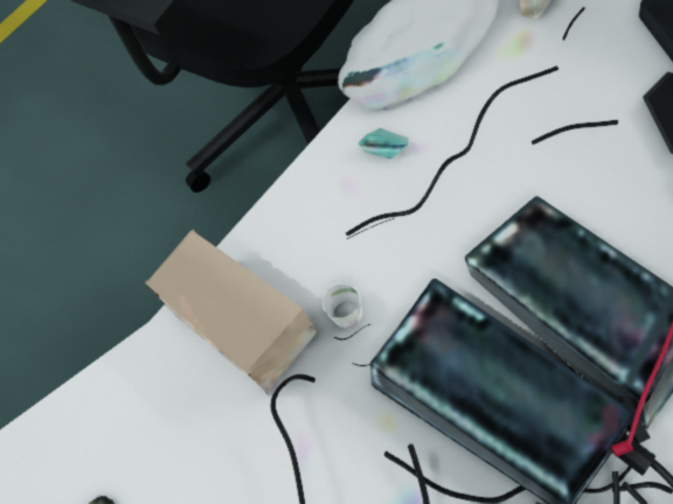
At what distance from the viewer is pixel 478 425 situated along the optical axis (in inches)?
33.56

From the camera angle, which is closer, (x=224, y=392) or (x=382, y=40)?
(x=224, y=392)

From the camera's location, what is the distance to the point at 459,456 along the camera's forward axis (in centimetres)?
89.3

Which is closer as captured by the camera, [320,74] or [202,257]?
[202,257]

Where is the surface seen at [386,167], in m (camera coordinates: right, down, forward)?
(0.066, -0.112, 1.085)

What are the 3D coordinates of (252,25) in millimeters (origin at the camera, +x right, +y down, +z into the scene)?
(-159, -434, 1580)

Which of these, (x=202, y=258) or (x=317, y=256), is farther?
(x=317, y=256)

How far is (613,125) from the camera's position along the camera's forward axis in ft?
3.43

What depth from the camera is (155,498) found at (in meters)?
0.94

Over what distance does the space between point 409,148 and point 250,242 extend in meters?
0.24

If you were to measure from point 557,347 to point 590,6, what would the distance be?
51.8 centimetres

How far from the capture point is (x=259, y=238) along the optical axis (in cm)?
107.3

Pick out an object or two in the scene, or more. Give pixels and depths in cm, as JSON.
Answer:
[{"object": "white bag", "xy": [421, 42], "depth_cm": 107.8}, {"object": "small cup", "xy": [345, 306], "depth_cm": 100.1}, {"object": "tan carton", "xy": [237, 302], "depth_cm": 92.4}, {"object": "small adapter", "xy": [670, 123], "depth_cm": 100.2}, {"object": "dark rectangular box", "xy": [557, 417], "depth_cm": 84.0}]

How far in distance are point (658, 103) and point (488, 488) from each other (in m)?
0.52

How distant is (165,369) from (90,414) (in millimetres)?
103

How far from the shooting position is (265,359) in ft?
2.98

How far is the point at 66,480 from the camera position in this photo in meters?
0.97

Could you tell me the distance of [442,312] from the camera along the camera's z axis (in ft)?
3.00
